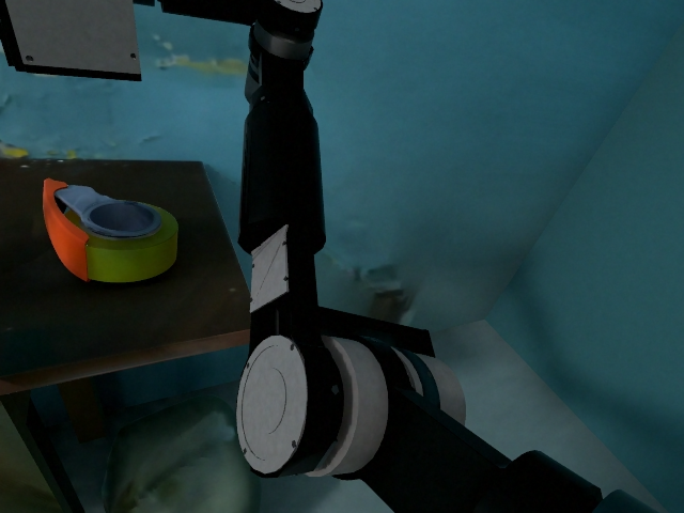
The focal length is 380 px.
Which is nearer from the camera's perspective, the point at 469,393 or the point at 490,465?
the point at 490,465

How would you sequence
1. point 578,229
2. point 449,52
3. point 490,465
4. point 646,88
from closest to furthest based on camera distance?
point 490,465, point 449,52, point 646,88, point 578,229

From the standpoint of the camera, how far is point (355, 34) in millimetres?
686

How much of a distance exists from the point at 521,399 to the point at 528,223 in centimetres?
65.1

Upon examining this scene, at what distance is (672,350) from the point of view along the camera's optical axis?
1.136 metres

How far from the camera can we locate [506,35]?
819mm

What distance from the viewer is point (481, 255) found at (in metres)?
1.363

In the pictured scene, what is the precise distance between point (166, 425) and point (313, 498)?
0.505 metres

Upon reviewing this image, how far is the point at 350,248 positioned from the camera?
1.045 metres

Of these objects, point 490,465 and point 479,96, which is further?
point 479,96

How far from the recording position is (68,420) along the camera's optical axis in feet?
3.329

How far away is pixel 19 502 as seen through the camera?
46.9 cm

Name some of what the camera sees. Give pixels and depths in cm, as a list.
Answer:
- orange tape dispenser (74, 228): 40.4 cm

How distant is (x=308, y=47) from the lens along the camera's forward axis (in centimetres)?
36.5

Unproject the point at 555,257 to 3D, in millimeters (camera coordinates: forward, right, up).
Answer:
(1411, 789, -2)

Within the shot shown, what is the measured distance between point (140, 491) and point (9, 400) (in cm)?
36.9

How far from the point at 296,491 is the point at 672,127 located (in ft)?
4.719

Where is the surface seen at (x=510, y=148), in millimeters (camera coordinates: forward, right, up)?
(1057, 467, 301)
